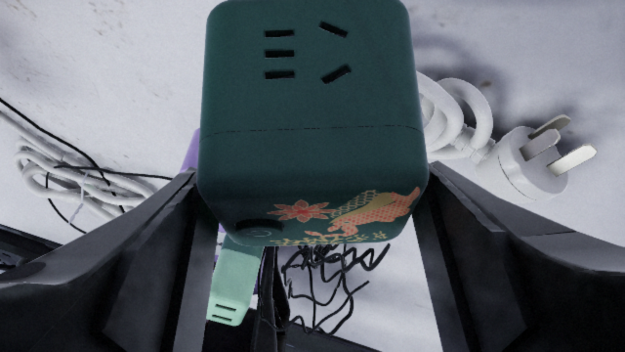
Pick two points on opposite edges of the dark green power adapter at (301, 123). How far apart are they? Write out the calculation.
Physical span ~ 5.5 cm
Endpoints: (200, 123), (422, 123)
Span in pixels = 422 - 200 = 222 px
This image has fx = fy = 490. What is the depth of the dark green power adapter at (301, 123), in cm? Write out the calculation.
Distance = focal length * physical span / span in pixels = 490 * 5.5 / 222 = 12.1 cm
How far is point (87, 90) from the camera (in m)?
0.340
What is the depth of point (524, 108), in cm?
21.5
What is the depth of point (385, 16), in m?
0.130
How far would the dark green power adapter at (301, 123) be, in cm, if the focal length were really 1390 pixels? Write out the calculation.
Distance = focal length * physical span / span in pixels = 1390 * 5.5 / 222 = 34.4 cm
